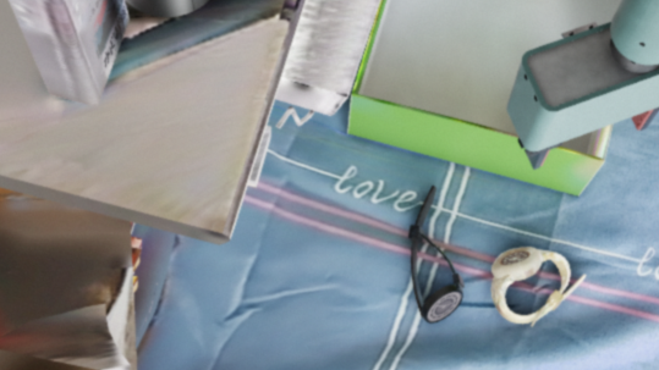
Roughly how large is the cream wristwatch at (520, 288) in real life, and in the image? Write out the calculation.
Actual size ~ 6.6 cm
Edge pixels: (498, 312), (555, 252)
Apparent size = sqrt((555 - 498)**2 + (312 - 252)**2) = 83 px
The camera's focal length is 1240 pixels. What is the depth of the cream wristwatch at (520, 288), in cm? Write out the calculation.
Depth = focal length * actual size / apparent size = 1240 * 6.6 / 83 = 98.6 cm
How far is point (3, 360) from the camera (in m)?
0.79
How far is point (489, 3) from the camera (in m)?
1.09
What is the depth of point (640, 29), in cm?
75.6
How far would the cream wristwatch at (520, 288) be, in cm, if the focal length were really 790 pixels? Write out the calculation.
Depth = focal length * actual size / apparent size = 790 * 6.6 / 83 = 62.8 cm
